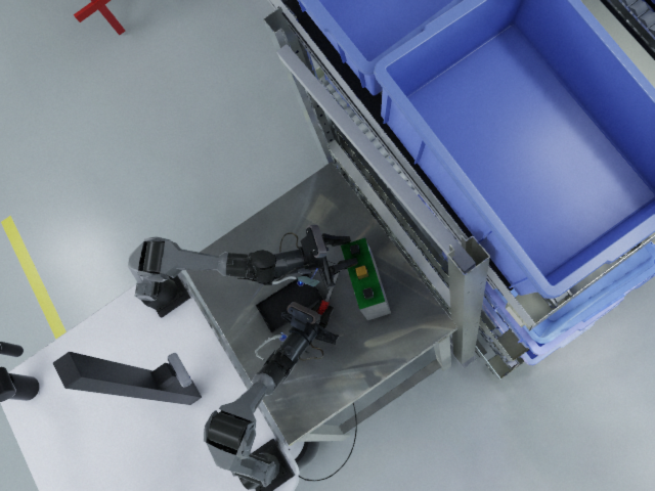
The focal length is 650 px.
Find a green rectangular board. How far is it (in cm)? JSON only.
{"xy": [368, 287], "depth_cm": 159.3}
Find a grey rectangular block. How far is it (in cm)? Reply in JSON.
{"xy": [381, 308], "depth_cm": 166.1}
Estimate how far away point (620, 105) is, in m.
1.150
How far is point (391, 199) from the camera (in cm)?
186.4
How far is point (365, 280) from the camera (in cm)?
162.1
